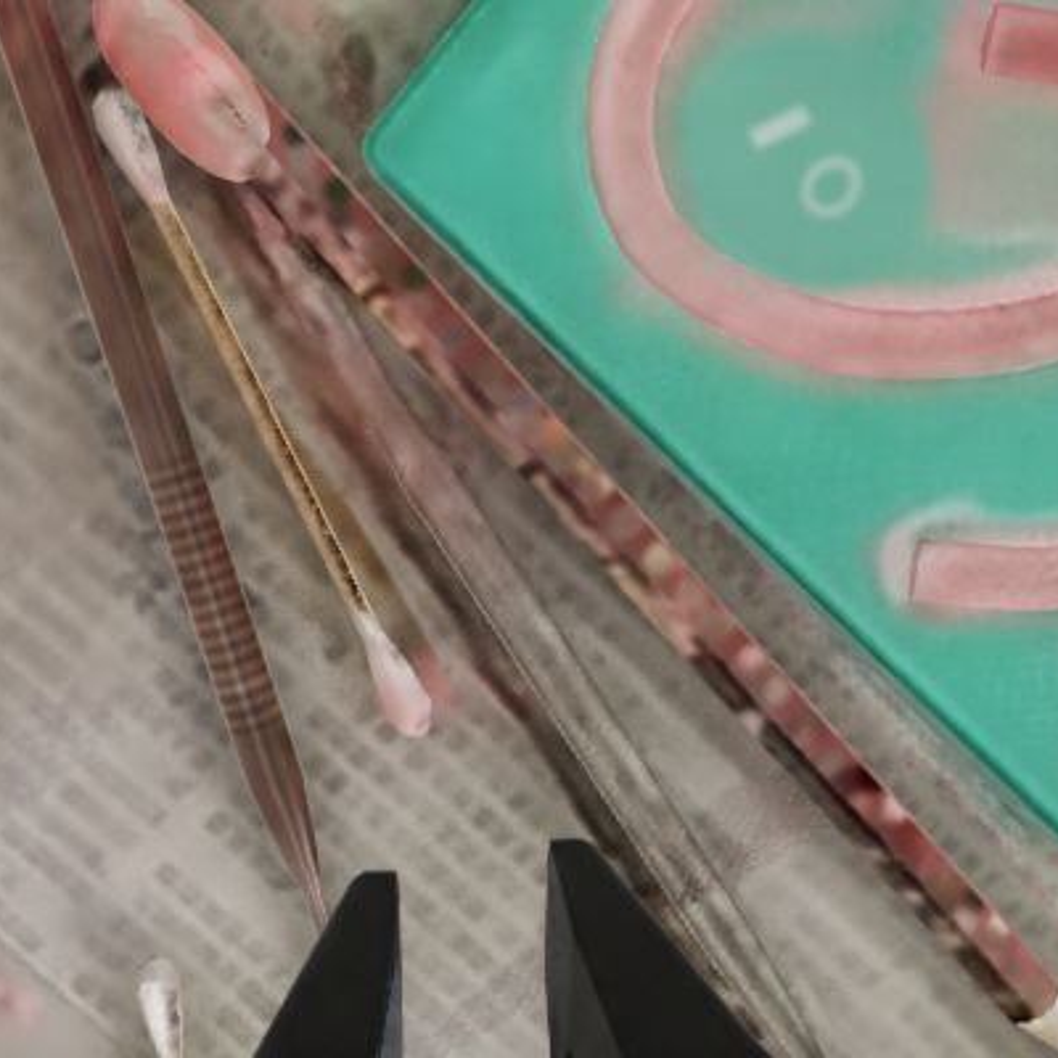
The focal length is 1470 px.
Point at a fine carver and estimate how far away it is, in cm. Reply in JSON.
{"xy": [236, 651], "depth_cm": 15.5}
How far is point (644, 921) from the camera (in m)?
0.09
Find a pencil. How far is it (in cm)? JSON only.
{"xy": [604, 519], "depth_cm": 15.2}
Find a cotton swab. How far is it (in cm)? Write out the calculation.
Pixel: (115, 117)
Edges: (104, 90), (423, 734)
Size in the image = sqrt((423 - 104)^2 + (734 - 90)^2) = 719 px
True size: about 7.4 cm
Distance = focal length * true size / size in the image = 1470 * 7.4 / 719 = 15.1 cm
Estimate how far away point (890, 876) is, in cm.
16.0
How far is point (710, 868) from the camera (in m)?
0.16
